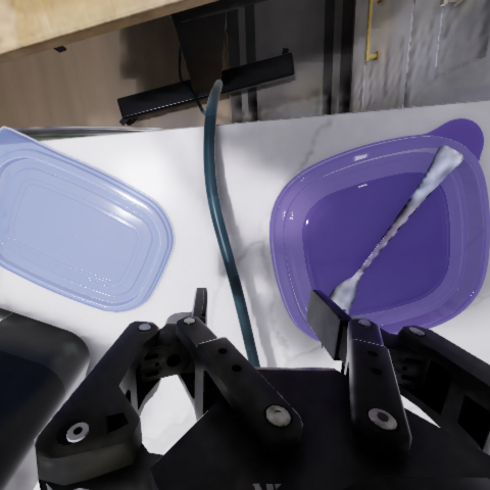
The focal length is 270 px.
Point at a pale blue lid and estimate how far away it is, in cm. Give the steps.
Position in the image: (23, 223)
Edge pixels: (41, 287), (97, 167)
Span in pixels = √((97 − 41)² + (287 − 167)²) = 132 px
Physical span ≈ 11.6 cm
Distance from the camera = focal length × physical span ÷ span in pixels = 270 × 11.6 ÷ 132 = 23.7 cm
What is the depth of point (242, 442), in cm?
6.5
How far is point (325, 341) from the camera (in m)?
0.14
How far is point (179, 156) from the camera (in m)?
0.21
